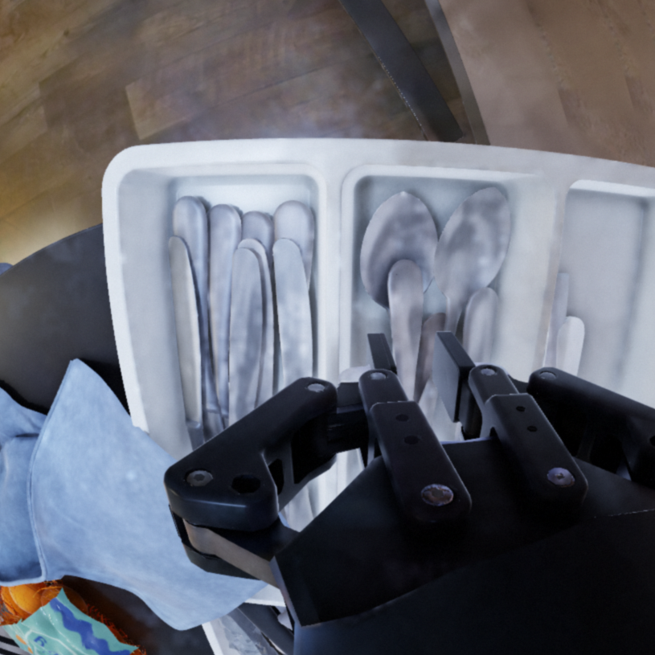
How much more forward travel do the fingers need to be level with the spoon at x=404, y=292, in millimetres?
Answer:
33 mm
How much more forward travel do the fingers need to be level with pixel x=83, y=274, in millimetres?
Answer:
54 mm
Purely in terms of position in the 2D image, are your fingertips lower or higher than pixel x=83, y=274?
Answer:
lower
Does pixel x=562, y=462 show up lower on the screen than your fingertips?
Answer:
yes
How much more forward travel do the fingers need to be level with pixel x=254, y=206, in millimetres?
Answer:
47 mm
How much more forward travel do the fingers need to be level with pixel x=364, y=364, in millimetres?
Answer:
44 mm
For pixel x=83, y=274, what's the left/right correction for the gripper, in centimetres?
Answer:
left 18 cm
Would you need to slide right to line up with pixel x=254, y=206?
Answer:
no
